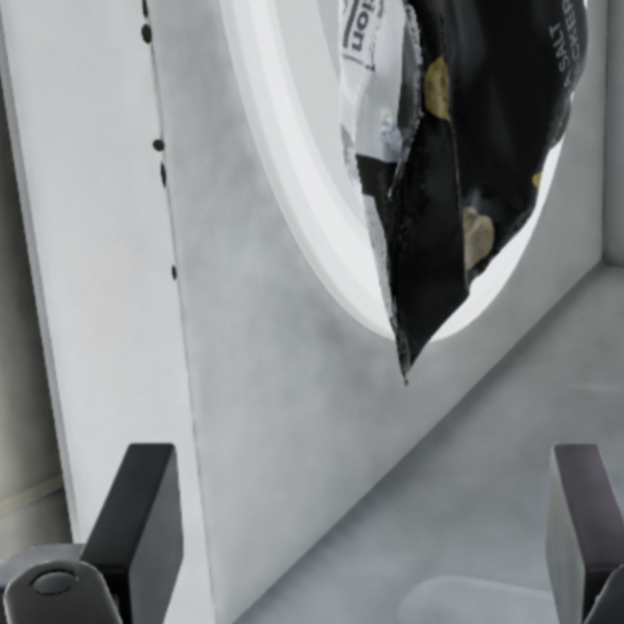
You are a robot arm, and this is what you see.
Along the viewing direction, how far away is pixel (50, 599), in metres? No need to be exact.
around 0.14 metres
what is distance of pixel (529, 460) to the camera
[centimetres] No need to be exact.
around 38 centimetres
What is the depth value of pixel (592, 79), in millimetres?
around 530 millimetres
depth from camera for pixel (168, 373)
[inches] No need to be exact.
around 11 inches
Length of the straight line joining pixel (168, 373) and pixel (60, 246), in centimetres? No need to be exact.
around 4 centimetres
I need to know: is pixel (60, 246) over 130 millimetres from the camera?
yes
